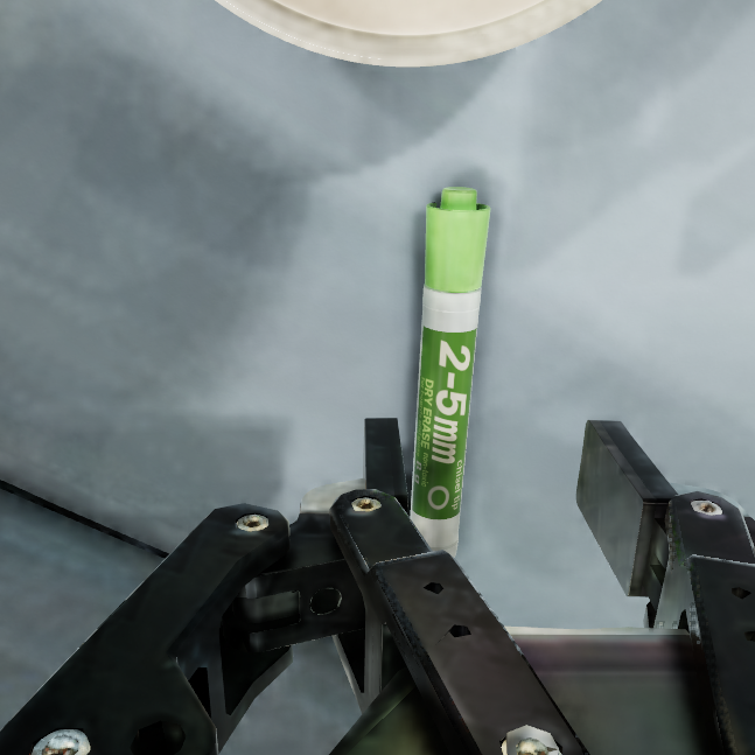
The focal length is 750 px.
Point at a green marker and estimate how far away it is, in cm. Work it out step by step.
Position in the image: (432, 494)
Endpoints: (416, 417), (468, 422)
Span in the image = sqrt((468 - 416)^2 + (422 - 417)^2) = 52 px
Physical span: about 1.6 cm
Depth = focal length * physical span / span in the image = 750 * 1.6 / 52 = 23.1 cm
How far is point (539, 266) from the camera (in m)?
0.223
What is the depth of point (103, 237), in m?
0.216
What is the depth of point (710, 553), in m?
0.113
